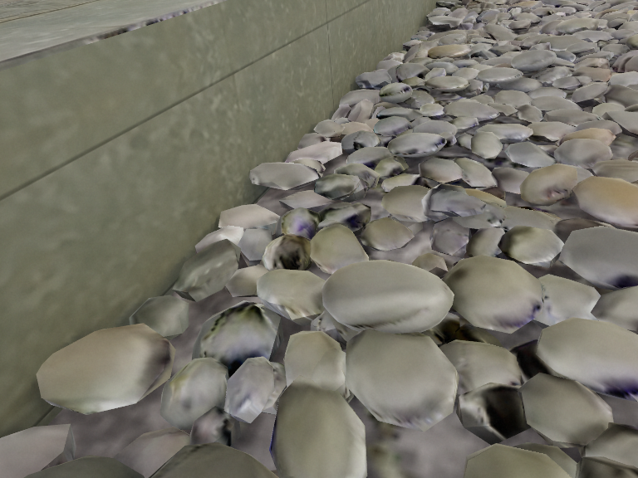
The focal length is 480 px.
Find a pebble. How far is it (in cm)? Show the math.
Location: (442, 51)
Endpoints: (427, 52), (471, 50)
Size in pixels = sqrt((471 - 427)^2 + (52 - 50)^2) = 44 px
True size: about 4.5 cm
Distance = focal length * true size / size in pixels = 480 * 4.5 / 44 = 49.1 cm
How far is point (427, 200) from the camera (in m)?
0.252
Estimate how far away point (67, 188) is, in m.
0.174
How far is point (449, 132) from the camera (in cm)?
33.8
